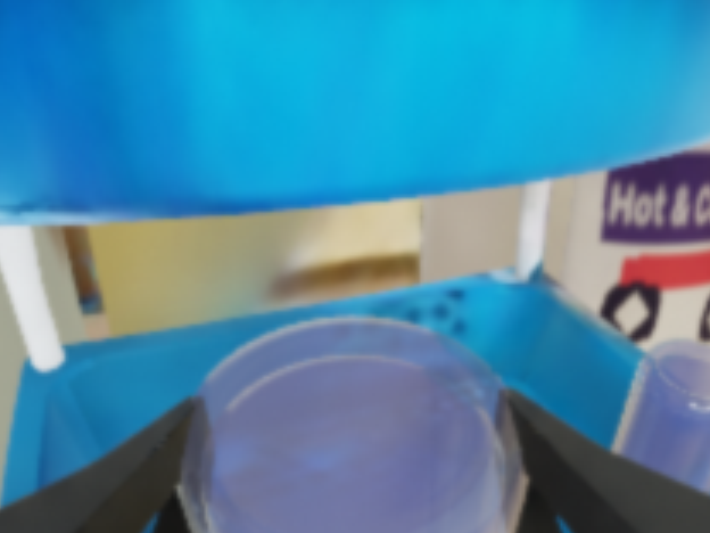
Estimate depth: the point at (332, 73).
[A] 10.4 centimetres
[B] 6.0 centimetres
A
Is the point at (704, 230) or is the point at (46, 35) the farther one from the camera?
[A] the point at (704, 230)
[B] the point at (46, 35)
A
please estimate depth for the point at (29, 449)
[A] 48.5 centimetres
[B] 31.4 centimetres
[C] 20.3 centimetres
B
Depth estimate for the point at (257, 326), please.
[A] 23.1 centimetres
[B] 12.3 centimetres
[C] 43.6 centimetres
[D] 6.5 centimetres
C
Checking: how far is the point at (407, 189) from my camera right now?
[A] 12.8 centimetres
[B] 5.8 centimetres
A
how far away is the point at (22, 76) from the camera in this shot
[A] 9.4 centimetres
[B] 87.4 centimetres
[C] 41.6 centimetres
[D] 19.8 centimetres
A
